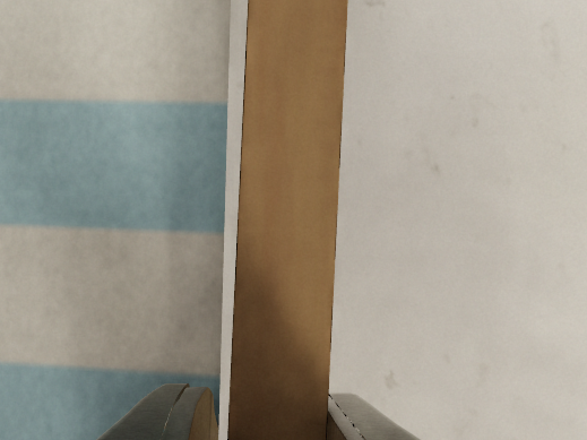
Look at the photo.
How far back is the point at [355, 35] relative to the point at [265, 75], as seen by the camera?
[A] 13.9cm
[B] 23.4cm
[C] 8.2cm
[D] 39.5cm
[A]
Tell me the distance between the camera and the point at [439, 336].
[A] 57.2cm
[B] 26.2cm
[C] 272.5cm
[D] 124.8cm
[B]
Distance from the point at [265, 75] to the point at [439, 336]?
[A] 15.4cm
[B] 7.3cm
[A]
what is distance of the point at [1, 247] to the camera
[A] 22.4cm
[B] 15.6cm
[B]
